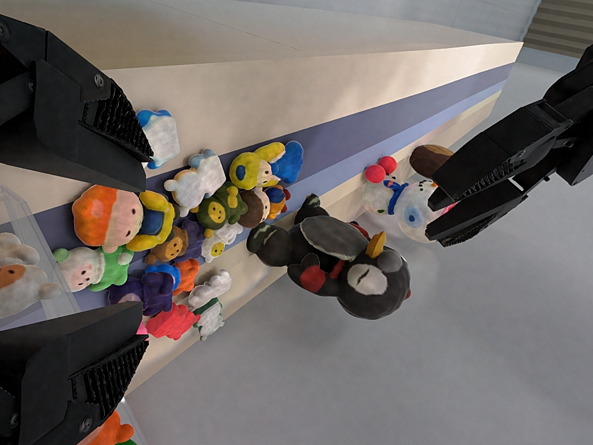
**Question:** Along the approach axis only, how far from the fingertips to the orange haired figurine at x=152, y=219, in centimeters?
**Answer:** 6.9 cm.

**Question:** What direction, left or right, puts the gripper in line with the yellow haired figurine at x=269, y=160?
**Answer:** Right.

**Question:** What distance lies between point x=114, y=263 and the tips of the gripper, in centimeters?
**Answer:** 9.6 cm.

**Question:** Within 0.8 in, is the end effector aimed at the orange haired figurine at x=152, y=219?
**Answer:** No.

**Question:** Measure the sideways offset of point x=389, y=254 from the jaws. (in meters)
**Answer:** Right: 0.173 m.

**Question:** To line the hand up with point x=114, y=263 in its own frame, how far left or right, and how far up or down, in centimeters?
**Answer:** Left: 6.0 cm / down: 1.3 cm.

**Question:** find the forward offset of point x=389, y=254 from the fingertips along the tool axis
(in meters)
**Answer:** 0.225 m.

